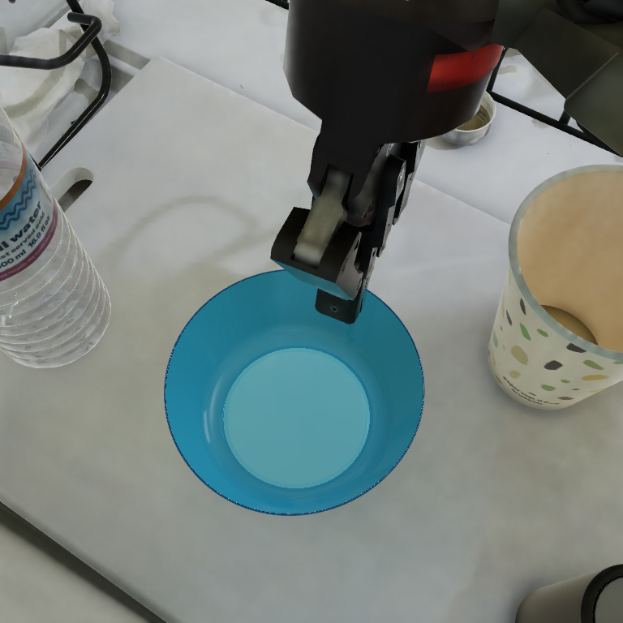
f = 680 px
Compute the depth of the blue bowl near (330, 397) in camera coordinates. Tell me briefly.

About 35.4 centimetres from the camera.

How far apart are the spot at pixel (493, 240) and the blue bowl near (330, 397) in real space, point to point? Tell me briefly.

Close to 14.3 centimetres.

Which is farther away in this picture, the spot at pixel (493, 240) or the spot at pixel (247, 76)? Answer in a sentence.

The spot at pixel (247, 76) is the more distant one.

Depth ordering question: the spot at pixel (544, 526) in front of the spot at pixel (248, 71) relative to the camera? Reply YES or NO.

YES

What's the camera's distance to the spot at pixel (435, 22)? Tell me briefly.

Somewhere near 19.8 centimetres.

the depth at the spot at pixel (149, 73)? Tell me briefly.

46.8 centimetres, roughly.

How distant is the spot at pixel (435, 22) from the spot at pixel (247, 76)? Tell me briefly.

~31.1 centimetres

